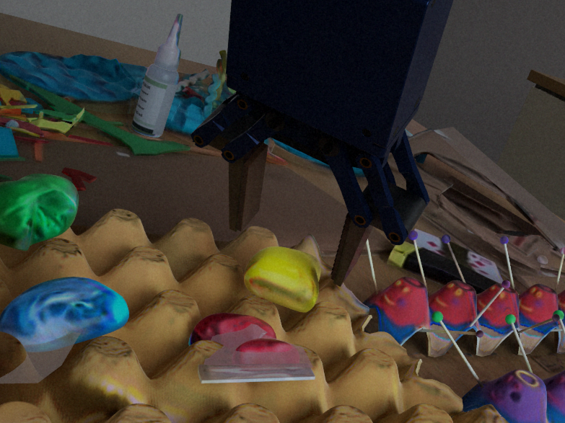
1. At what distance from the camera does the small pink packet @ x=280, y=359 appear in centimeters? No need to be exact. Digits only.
38
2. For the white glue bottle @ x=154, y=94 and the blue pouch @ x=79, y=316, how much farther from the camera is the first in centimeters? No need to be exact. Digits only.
45
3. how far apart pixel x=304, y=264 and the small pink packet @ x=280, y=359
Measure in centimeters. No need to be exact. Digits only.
9
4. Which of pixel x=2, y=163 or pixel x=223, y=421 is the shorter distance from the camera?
pixel x=223, y=421
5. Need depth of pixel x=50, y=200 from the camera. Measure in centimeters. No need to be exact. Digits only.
43
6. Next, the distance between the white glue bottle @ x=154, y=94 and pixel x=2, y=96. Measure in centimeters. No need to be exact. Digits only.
14
